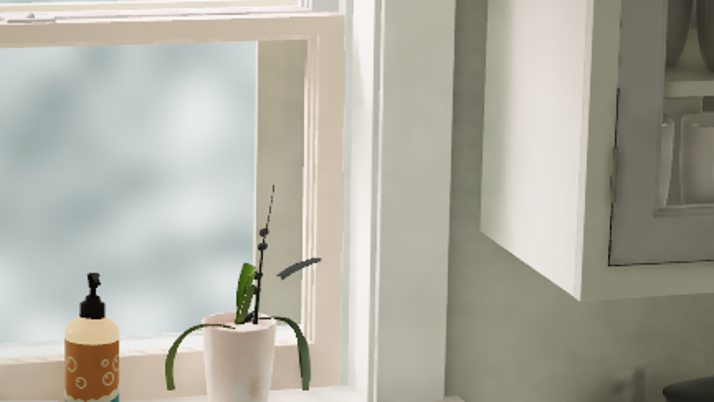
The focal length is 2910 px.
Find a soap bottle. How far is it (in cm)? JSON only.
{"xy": [99, 366], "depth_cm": 335.6}
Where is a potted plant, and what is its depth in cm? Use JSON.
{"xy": [245, 349], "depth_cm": 341.7}
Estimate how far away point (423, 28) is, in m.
3.412
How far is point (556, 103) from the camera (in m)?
3.273
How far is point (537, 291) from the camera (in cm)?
358.3
